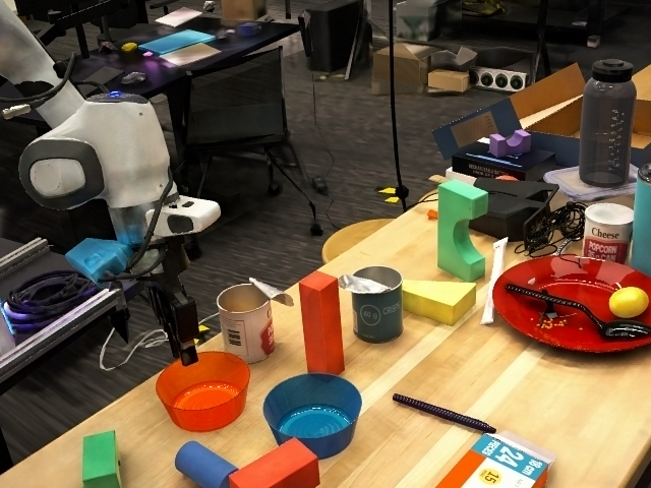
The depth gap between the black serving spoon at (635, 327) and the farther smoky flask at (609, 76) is 9 in.
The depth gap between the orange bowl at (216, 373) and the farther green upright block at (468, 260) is 7 in.
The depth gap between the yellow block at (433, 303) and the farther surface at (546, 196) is 10 in.
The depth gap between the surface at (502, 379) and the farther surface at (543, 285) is 8 in.
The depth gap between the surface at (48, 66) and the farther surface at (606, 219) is 9 in.
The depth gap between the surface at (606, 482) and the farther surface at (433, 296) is 11 in.
